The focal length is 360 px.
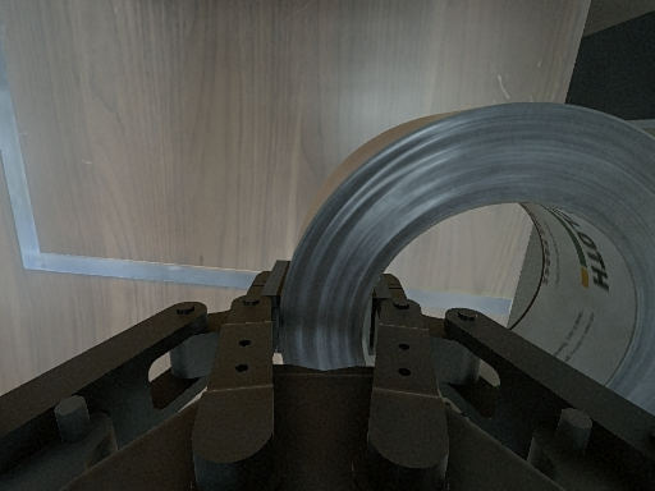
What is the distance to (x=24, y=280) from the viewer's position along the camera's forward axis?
1.148 feet

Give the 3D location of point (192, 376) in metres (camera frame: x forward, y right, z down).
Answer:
(0.106, -0.039, 0.038)

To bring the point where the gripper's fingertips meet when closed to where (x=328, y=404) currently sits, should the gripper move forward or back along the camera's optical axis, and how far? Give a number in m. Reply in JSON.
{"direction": "back", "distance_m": 0.079}

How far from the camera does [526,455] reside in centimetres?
8.3

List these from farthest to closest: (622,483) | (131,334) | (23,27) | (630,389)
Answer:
(23,27), (630,389), (131,334), (622,483)

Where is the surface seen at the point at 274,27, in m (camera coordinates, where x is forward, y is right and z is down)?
(0.282, -0.041, -0.170)

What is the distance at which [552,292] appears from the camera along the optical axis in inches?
6.02

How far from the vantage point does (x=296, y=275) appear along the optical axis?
0.352ft

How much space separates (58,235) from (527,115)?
0.39 metres

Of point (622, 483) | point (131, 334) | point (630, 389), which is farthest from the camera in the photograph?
point (630, 389)

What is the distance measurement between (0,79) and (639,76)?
73.4 cm

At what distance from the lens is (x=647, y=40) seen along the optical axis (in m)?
0.49

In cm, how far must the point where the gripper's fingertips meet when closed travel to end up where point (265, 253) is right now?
19.7

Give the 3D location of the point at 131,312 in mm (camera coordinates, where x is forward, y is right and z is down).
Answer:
(359, -195, 67)

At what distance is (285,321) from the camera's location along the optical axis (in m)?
0.11

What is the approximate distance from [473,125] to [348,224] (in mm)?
42

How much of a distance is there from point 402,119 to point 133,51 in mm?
223

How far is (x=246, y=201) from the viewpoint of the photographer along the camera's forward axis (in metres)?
0.32

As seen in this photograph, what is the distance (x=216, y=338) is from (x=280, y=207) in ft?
0.75

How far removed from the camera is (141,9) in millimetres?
280

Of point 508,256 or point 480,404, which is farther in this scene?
point 508,256

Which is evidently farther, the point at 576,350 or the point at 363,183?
the point at 576,350

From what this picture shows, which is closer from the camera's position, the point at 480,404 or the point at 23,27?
the point at 480,404

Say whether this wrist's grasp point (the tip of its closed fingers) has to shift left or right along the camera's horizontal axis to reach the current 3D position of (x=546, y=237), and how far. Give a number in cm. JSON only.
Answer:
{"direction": "right", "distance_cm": 9.0}

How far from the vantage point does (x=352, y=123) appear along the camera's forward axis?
30.3cm

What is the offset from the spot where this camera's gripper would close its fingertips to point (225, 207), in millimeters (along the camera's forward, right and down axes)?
(175, -91, -52)

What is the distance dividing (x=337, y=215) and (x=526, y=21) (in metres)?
0.28
